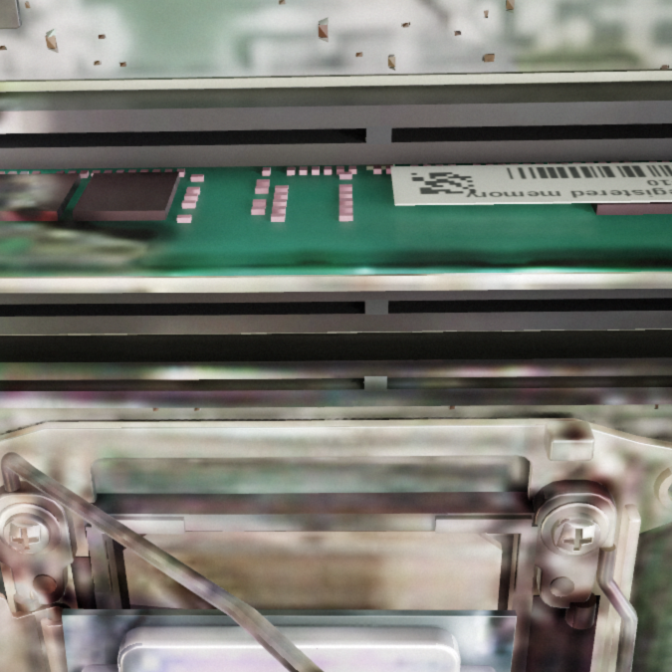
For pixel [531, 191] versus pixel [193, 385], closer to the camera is pixel [531, 191].
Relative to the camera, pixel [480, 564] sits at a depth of 0.148 meters.
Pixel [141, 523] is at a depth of 0.142 meters.
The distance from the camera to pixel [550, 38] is 0.117 meters.
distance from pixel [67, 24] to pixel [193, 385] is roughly 0.043 meters
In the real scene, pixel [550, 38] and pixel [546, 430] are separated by 0.047 meters, point to point.
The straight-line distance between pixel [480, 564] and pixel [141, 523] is 0.045 meters.
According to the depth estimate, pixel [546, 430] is 0.136 meters from the camera.
